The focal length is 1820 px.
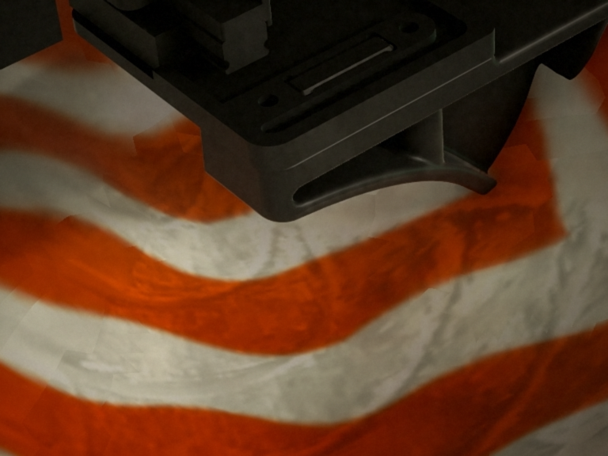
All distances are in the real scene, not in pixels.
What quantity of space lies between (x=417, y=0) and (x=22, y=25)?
0.264 feet

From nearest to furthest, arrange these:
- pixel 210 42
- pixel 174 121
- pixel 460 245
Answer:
pixel 210 42
pixel 460 245
pixel 174 121

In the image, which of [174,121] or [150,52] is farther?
[174,121]

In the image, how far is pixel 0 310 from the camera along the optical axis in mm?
331

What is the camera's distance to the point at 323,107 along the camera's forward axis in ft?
0.972

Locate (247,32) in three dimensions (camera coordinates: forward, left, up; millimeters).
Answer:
(297, 9, 32)

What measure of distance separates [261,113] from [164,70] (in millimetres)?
22

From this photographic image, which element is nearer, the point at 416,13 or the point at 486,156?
the point at 416,13

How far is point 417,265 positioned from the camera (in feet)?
1.153

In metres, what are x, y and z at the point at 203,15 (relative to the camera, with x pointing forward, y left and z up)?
(0.296, 0.016, 0.035)

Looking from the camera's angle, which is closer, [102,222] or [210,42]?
[210,42]

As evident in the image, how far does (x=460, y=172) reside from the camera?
332mm

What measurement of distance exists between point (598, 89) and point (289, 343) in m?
0.076

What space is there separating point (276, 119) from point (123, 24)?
0.118 feet

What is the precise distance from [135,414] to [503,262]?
2.92 inches

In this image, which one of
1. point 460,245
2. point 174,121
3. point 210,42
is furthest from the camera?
point 174,121

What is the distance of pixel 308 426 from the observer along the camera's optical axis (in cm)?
33.7

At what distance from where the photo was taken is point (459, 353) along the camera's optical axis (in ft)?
1.108

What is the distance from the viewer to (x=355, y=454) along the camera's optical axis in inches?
13.02

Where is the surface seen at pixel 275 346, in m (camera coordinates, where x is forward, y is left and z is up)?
(0.351, 0.005, -0.023)

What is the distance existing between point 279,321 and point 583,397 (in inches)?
2.65

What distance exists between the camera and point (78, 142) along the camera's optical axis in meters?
0.382

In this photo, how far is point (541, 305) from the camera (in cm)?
33.3
